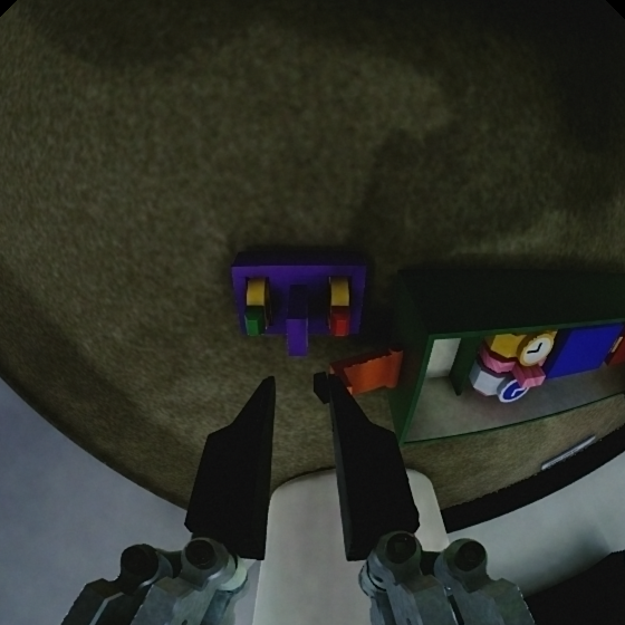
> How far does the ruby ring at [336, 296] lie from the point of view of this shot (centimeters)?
13.3 cm
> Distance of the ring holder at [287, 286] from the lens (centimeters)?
14.0 cm
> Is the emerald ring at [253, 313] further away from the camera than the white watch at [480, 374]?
no
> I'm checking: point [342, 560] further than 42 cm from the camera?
no
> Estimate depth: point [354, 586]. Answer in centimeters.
17.0 cm
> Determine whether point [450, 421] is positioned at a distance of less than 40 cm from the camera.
yes
